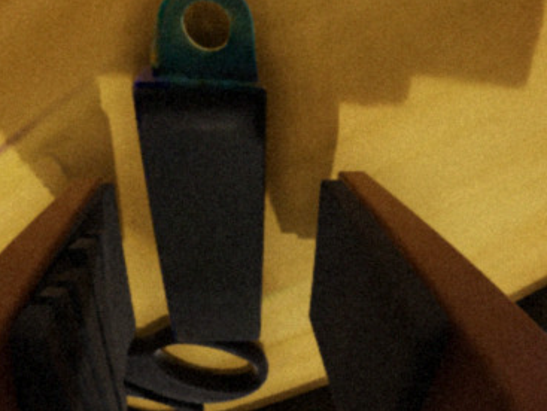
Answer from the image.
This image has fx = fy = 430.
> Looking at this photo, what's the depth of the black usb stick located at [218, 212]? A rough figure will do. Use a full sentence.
The black usb stick located at [218, 212] lies at roughly 3 inches from the camera.
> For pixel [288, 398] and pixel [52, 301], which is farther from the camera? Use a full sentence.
Between pixel [288, 398] and pixel [52, 301], the more distant from the lens is pixel [288, 398].
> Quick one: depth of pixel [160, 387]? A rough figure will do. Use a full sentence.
The z-distance from the camera to pixel [160, 387] is 4 inches.
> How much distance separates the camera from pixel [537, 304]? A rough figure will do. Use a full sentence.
The z-distance from the camera to pixel [537, 304] is 4 inches.
